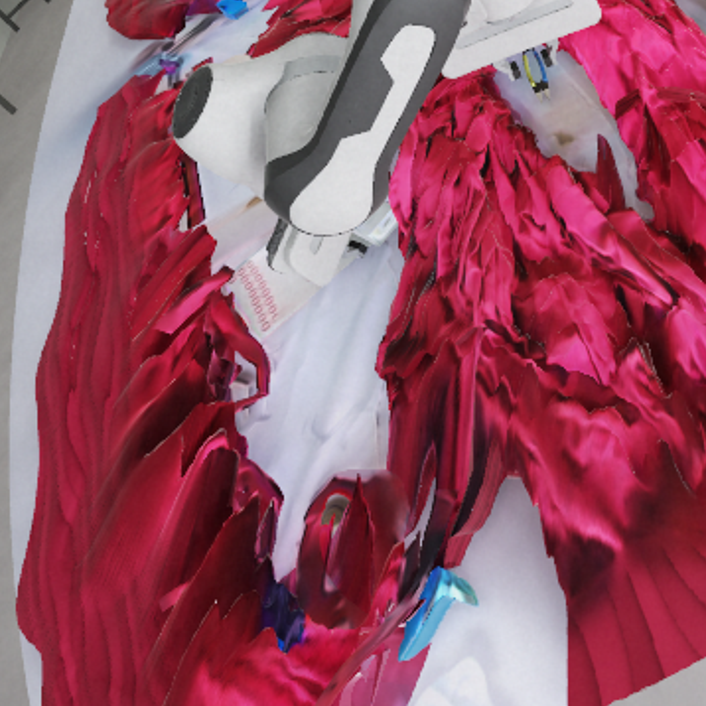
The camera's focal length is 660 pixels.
range to the blue clip located at (x=444, y=594) = 53 cm
shallower of the spot at (x=73, y=196) and the spot at (x=243, y=58) = the spot at (x=243, y=58)
range to the spot at (x=210, y=324) = 81 cm
the spot at (x=517, y=318) distance from viewpoint = 57 cm
the spot at (x=172, y=695) depth from viewpoint = 59 cm
camera depth of the spot at (x=570, y=612) = 43 cm
the spot at (x=417, y=584) range from camera = 53 cm
